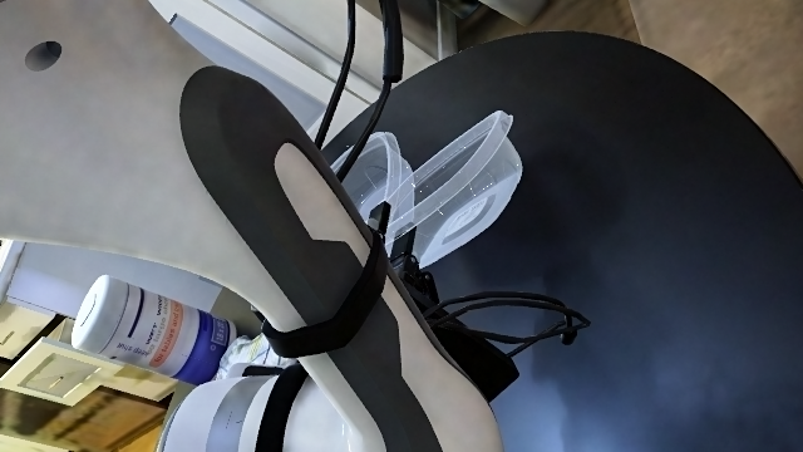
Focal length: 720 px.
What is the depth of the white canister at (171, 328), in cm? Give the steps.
Actual size ~ 10.6 cm
Opposite edges: (155, 372), (182, 302)
Size in pixels = sqrt((182 - 155)**2 + (372 - 302)**2) = 75 px
Distance from the camera = focal length * actual size / size in pixels = 720 * 10.6 / 75 = 101.8 cm
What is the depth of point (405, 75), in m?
2.438
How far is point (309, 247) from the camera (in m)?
0.259
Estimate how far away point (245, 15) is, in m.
2.224
